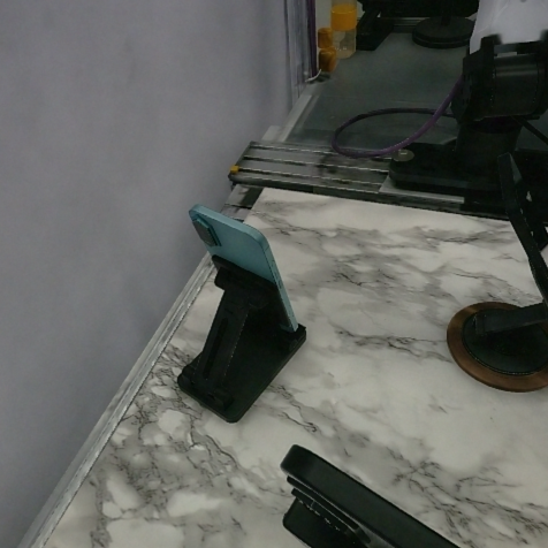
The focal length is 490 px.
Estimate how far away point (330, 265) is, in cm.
52.8
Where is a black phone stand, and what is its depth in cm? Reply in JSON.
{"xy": [507, 334], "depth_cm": 42.8}
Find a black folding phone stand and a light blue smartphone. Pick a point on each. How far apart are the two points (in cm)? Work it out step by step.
Black folding phone stand: at (235, 342), depth ≈ 40.0 cm
Light blue smartphone: at (237, 248), depth ≈ 36.4 cm
Difference in the image plane ≈ 7.5 cm
Depth difference = 40.0 − 36.4 = 3.6 cm
Total distance = √(difference in the image plane² + depth difference²) = √(7.5² + 3.6²) = 8.3 cm
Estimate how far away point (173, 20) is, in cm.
48.2
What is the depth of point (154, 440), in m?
0.409
